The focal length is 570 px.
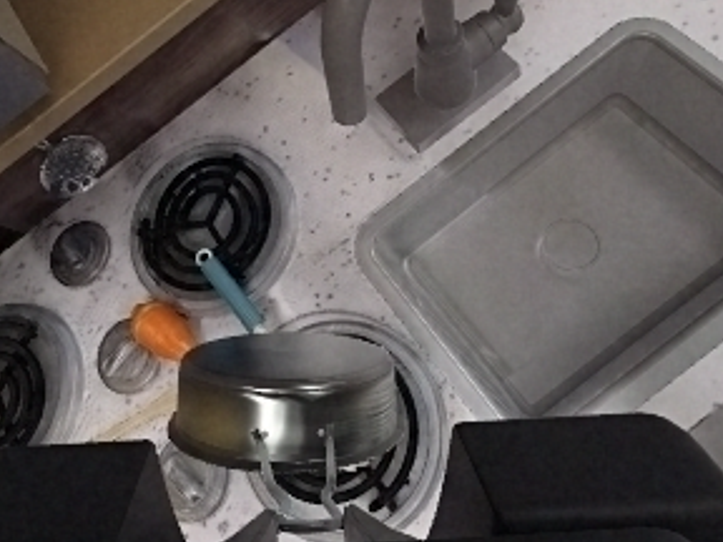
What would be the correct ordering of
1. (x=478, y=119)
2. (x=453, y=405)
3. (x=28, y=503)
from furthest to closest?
(x=478, y=119)
(x=453, y=405)
(x=28, y=503)

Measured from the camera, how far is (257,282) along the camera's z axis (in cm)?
39.6

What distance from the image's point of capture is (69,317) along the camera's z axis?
1.416ft

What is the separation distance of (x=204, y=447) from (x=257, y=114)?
11.59 inches

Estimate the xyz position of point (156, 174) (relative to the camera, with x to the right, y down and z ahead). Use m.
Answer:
(-0.164, -0.078, 0.428)

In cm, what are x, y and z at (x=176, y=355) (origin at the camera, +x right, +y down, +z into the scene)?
(-12.8, 5.3, 38.7)

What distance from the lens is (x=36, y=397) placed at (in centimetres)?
40.3

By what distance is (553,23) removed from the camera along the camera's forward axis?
0.41m

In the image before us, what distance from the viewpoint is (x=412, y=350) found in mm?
378

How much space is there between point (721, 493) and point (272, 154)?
40.6 cm

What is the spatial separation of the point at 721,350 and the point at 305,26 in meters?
0.36

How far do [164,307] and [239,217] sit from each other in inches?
3.19

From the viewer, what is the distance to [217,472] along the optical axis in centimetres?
38.5

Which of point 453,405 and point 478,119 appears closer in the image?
point 453,405

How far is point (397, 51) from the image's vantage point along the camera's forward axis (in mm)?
424

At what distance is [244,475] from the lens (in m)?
0.39
